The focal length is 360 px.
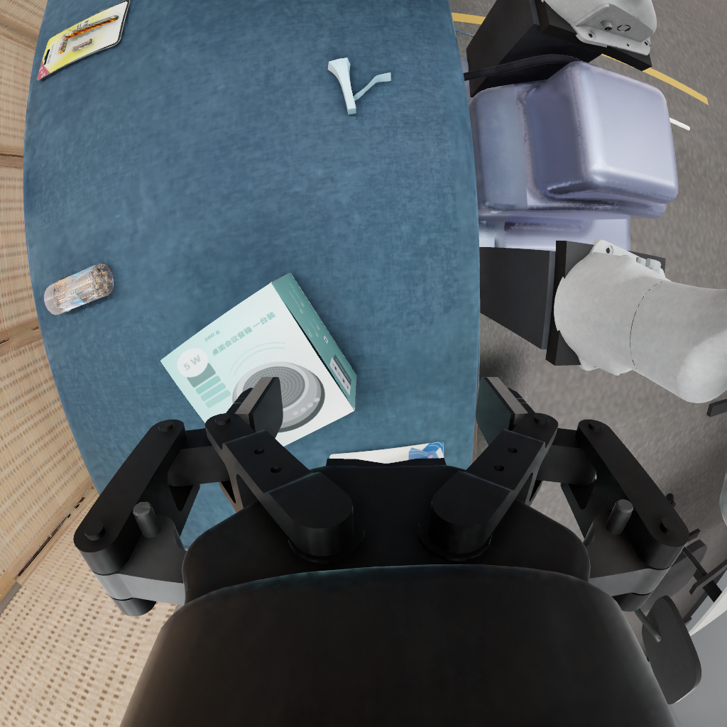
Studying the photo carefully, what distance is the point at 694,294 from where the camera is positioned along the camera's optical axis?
0.22 meters

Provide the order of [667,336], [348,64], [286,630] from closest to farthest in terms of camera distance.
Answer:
[286,630], [667,336], [348,64]

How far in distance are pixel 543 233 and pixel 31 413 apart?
1397 millimetres

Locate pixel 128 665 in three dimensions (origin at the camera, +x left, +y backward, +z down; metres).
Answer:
(0.392, -0.349, 0.505)

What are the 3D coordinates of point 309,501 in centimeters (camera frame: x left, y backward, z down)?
(1.0, -6.2, 2.5)

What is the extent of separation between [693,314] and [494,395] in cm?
25.3

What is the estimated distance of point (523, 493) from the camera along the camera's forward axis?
3.38 inches

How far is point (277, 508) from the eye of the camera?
0.205 feet

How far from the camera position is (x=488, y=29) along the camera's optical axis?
17.51 inches

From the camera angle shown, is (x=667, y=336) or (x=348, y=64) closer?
(x=667, y=336)

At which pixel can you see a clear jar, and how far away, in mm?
(94, 285), 373 mm

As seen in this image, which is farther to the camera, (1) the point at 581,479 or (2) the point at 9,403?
(2) the point at 9,403

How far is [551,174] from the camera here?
0.45 m

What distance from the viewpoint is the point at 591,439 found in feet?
0.30

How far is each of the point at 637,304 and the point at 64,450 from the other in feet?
4.18

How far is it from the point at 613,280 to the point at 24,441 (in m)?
1.24

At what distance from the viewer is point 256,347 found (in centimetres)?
35.7

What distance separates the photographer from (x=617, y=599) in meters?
0.06
